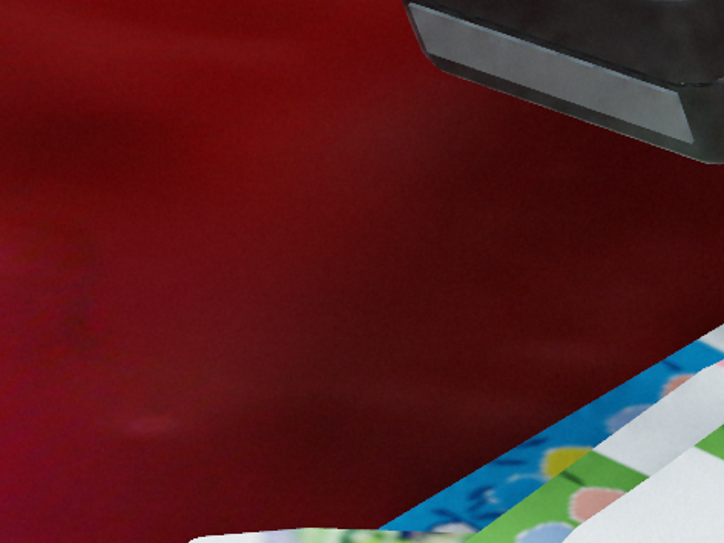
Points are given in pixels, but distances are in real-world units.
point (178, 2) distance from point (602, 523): 18 cm
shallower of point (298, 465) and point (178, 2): Point (298, 465)
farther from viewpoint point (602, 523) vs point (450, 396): Point (450, 396)
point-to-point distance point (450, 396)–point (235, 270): 4 cm
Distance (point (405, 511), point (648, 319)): 5 cm
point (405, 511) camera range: 50 cm
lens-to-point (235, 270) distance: 55 cm
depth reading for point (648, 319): 53 cm
